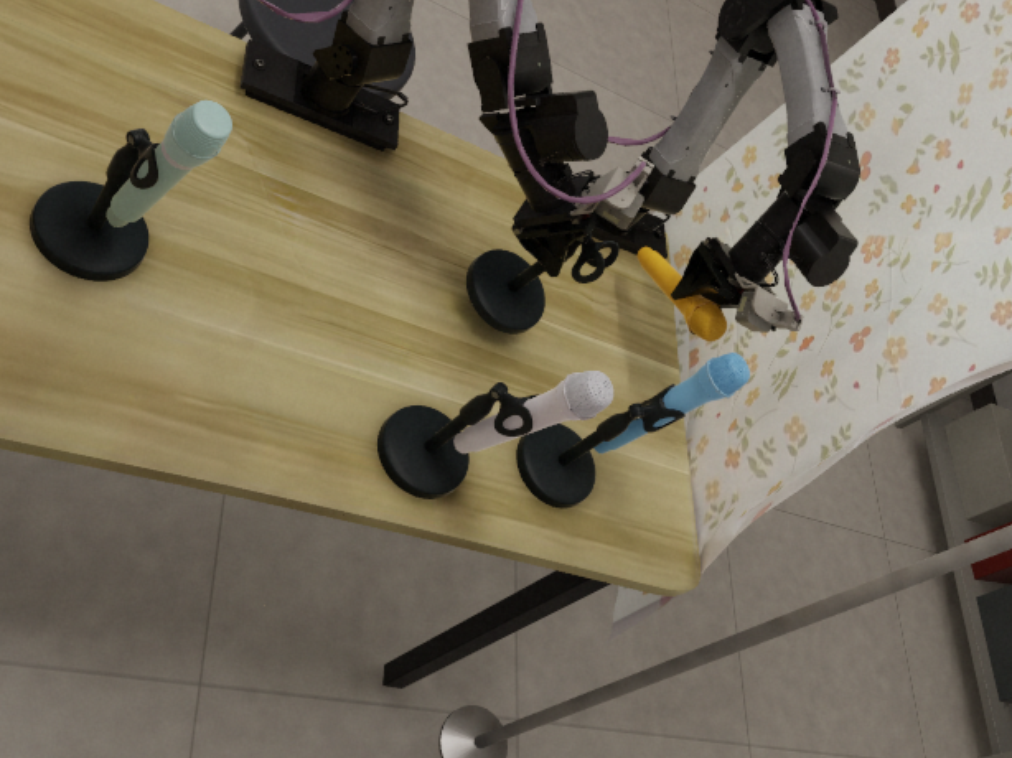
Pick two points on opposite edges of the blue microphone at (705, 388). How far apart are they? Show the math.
Actual size ~ 9.9 cm
Opposite edges: (678, 410), (744, 359)
Apparent size = sqrt((744 - 678)**2 + (410 - 359)**2) = 83 px
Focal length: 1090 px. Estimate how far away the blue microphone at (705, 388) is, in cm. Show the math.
Depth = focal length * actual size / apparent size = 1090 * 9.9 / 83 = 130.0 cm
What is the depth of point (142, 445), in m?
1.088
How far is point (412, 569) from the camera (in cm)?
207.5
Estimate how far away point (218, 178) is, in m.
1.278
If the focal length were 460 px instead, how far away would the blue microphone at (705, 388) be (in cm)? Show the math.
Depth = focal length * actual size / apparent size = 460 * 9.9 / 83 = 54.9 cm
